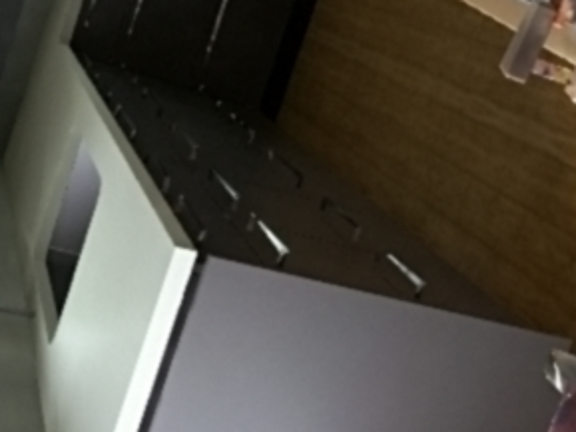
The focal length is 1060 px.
Q: Tell me: the spot at pixel column 567, row 2 or the spot at pixel column 429, row 301, which is nearer the camera?
A: spot at pixel column 567, row 2
Q: Would you say the spot at pixel column 409, row 407 lies more than 4 feet from where the camera is?
A: yes
Q: Could you estimate how far the spot at pixel column 190, row 385 is from the camera (feet)? A rough figure will do. Number only.
A: 6
Q: What depth does the camera see the spot at pixel column 465, row 341 at (feet)? A rough figure will do. Number only.
A: 7
Q: What's the distance to the spot at pixel column 319, row 427 from the camera position (feet)? A rough figure will do. Number only.
A: 6
Q: How far from the camera would you say the spot at pixel column 210, row 267 is (feet)? A rough figure will do. Number only.
A: 6
